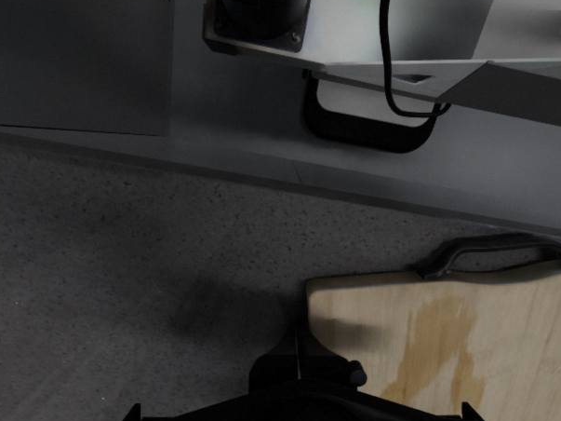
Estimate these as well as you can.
> Tell me the distance from the camera to point (254, 373).
~10.9 centimeters
> So how far away from us is point (175, 346) in this picture?
~18.6 centimeters
> Please tell me the depth of point (393, 299) as seen from the camera.
~14.8 centimeters
> How far back from the lens is point (468, 390)?
~17.1 centimeters
> Point (435, 271) and point (291, 253): distance?
~9.9 centimeters
> Depth reading at point (291, 253)?
~16.0 centimeters
> is point (299, 261) closer than 6.9 centimeters to the camera
Nope
